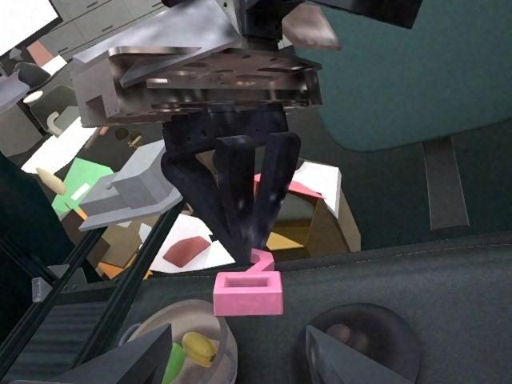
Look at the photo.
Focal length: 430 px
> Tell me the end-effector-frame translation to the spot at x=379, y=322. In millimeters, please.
118 mm to the right, 110 mm down and 211 mm forward.
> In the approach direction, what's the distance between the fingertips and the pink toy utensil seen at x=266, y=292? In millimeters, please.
25 mm.
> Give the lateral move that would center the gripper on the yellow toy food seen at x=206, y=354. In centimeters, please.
4.4 cm to the left.
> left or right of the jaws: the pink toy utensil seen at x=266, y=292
Right.
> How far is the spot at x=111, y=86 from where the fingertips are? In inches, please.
4.4 in.
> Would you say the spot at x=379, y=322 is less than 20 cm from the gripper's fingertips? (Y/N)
N.
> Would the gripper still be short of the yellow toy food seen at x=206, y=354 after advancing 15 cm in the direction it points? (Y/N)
Y.
